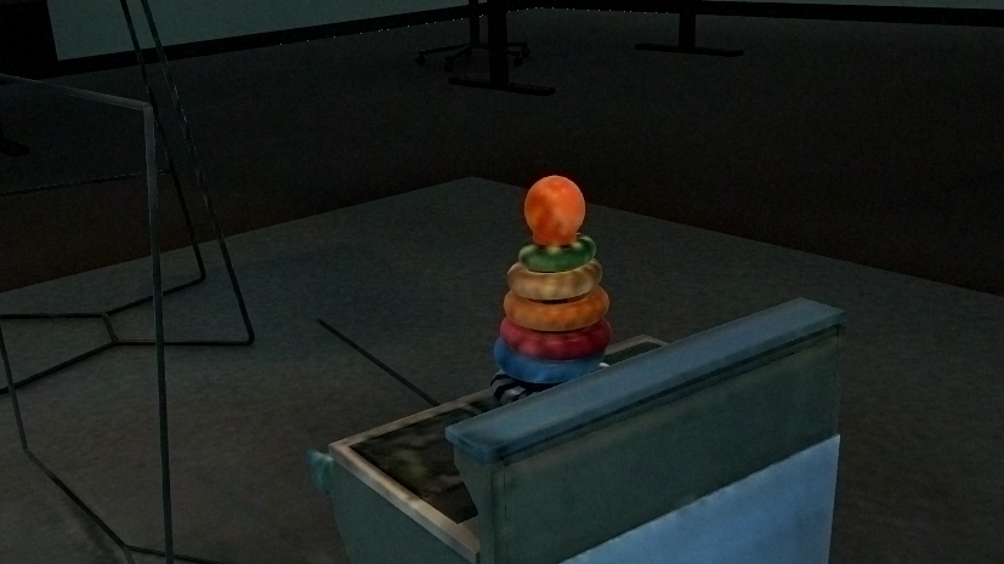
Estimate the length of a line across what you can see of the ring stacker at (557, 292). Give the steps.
True size ≈ 8.1 cm
Endpoints: (509, 288), (608, 298)
Size in pixels = sqrt((608 - 509)^2 + (298 - 288)^2) = 100 px
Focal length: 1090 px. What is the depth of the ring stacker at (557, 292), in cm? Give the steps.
Depth = focal length * true size / size in pixels = 1090 * 8.1 / 100 = 88.3 cm
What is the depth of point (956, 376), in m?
1.83
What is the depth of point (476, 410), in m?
0.94
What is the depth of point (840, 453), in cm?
161.5
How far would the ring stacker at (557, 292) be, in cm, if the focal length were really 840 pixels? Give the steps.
Depth = focal length * true size / size in pixels = 840 * 8.1 / 100 = 68.0 cm
